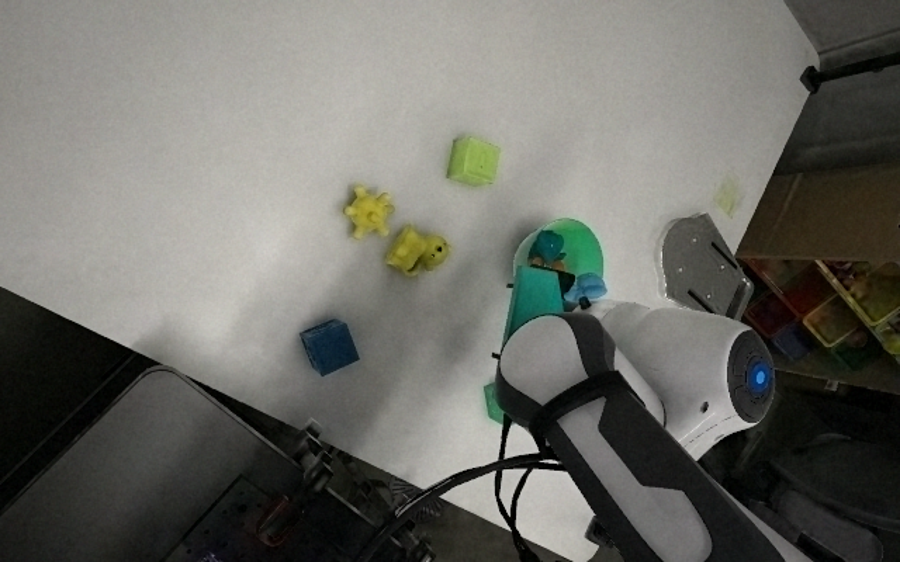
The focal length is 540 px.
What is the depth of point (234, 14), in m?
0.671
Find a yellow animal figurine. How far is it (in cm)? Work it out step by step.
Position in the image: (433, 246)
Edges: (396, 239), (438, 265)
Apparent size = √((438 − 396)² + (265 − 239)²) = 49 px
Actual size ≈ 7.1 cm
Depth = focal length × actual size ÷ apparent size = 540 × 7.1 ÷ 49 = 78.2 cm
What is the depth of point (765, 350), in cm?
41.0
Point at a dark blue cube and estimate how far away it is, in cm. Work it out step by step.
Position in the image: (326, 343)
Edges: (308, 355), (351, 338)
Apparent size = √((351 − 308)² + (355 − 338)²) = 46 px
Actual size ≈ 6.3 cm
Depth = focal length × actual size ÷ apparent size = 540 × 6.3 ÷ 46 = 74.0 cm
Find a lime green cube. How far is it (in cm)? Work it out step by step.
Position in the image: (481, 159)
Edges: (450, 157), (497, 166)
Apparent size = √((497 − 450)² + (166 − 157)²) = 48 px
Actual size ≈ 7.5 cm
Depth = focal length × actual size ÷ apparent size = 540 × 7.5 ÷ 48 = 84.4 cm
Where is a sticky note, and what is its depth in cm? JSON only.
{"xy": [727, 198], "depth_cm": 110.6}
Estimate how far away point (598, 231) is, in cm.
95.6
